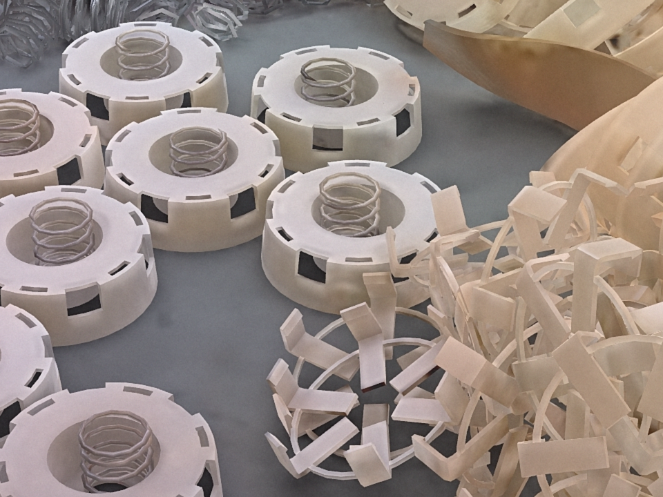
the plastic ring at (445, 468) observed depth: 19 inches
camera depth of the curved brown strip at (532, 68): 26 inches
the point at (166, 195) observed depth: 24 inches
the point at (390, 80) or the point at (256, 412) in front: The point at (256, 412)
how much farther the point at (25, 248) is than the point at (427, 461): 4 inches
farther target (the point at (468, 74), the point at (141, 452)): The point at (468, 74)
